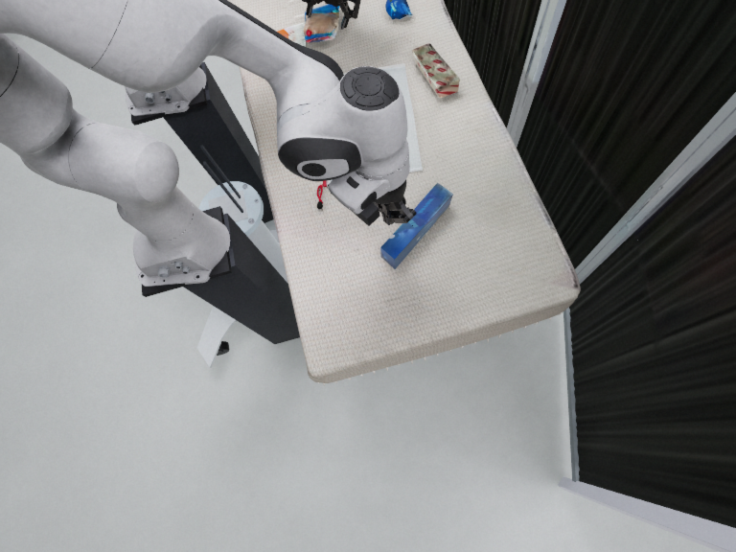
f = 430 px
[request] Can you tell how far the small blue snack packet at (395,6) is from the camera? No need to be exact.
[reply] 114 centimeters
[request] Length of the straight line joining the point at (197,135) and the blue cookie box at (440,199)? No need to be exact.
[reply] 78 centimeters
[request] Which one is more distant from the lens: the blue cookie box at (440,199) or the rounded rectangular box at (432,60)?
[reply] the rounded rectangular box
